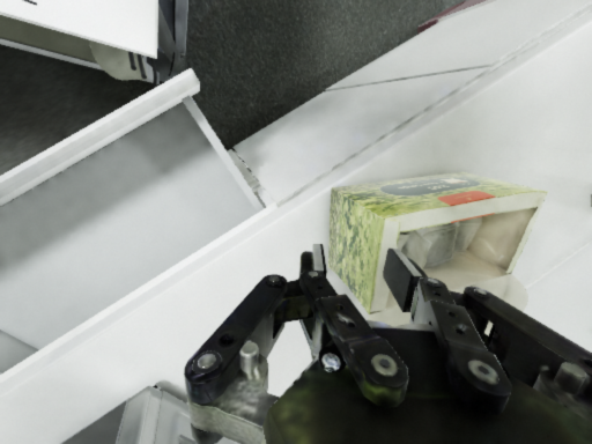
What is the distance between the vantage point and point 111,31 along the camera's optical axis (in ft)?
1.085

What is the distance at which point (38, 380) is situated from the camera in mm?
330

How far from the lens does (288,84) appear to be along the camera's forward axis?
1.113 m

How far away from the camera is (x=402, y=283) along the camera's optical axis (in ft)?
0.441

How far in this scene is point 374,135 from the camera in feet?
1.426

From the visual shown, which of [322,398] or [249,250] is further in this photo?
[249,250]

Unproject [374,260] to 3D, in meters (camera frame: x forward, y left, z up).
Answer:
(0.279, -0.087, -0.043)

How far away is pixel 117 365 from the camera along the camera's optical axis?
0.359 meters

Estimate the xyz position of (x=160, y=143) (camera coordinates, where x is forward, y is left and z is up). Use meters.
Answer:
(0.433, 0.237, 0.136)

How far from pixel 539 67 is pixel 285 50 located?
3.042 ft

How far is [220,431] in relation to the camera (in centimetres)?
6.9

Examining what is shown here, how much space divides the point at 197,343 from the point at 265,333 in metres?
0.360

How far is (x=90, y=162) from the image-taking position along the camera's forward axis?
1.351ft

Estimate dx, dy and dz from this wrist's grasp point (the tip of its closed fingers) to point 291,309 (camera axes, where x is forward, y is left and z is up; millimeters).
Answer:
(-53, 39, -16)

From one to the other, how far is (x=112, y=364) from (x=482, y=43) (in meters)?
0.924

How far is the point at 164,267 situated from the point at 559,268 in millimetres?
996

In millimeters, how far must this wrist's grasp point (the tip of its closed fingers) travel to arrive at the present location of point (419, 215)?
143

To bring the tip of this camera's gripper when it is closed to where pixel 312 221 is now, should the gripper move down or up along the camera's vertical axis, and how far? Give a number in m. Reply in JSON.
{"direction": "up", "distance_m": 0.025}

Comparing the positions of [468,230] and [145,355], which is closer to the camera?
[145,355]

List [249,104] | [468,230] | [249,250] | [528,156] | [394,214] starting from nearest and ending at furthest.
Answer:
[394,214]
[249,250]
[468,230]
[528,156]
[249,104]

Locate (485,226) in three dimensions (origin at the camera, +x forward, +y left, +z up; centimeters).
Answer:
(40.8, -31.0, -0.7)

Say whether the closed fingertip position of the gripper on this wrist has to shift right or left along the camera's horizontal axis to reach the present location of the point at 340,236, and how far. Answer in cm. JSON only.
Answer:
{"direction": "right", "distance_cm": 2.5}

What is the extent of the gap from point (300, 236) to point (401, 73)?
0.586m

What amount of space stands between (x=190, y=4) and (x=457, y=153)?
3.478 ft

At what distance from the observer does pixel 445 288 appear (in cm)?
11.4

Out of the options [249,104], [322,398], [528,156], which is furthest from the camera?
[249,104]

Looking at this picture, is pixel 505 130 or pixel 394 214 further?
pixel 505 130
